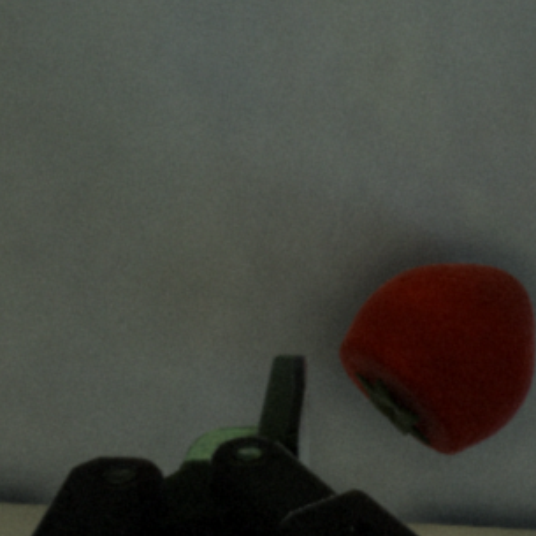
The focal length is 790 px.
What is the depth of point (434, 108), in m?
0.19
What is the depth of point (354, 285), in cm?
20.6
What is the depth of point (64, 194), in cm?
19.5
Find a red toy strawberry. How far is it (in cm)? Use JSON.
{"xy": [470, 366], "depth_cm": 16.8}
